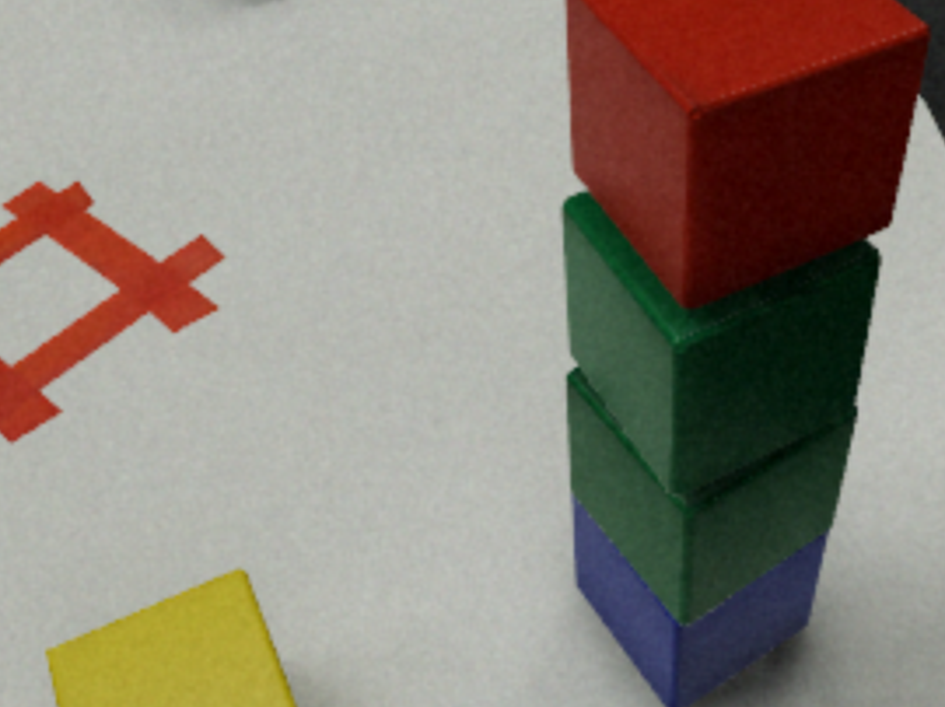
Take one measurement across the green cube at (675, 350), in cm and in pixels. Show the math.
True size ≈ 6.7 cm
Opposite edges: (567, 332), (860, 383)
Size in the image = √((860 − 567)² + (383 − 332)²) = 297 px
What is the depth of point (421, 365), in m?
0.428
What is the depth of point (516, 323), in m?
0.441
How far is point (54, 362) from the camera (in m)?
0.432
